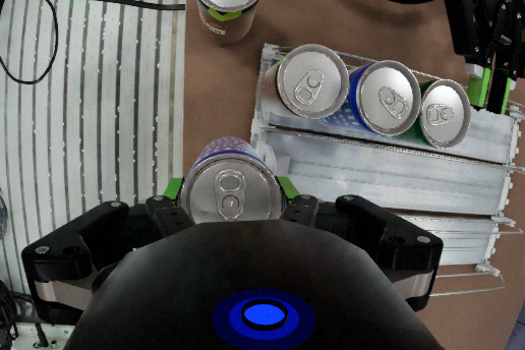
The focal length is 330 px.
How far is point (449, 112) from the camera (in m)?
0.208
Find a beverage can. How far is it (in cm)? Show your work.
Pixel: (293, 91)
Opposite edges: (305, 44), (305, 117)
Apparent size = 117 - 44 = 73 px
Real size ~ 5.1 cm
Depth = focal length * real size / apparent size = 330 * 5.1 / 73 = 23.1 cm
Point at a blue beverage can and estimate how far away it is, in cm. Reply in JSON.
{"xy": [393, 92], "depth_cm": 20.7}
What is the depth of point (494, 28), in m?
0.220
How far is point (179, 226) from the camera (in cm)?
10.5
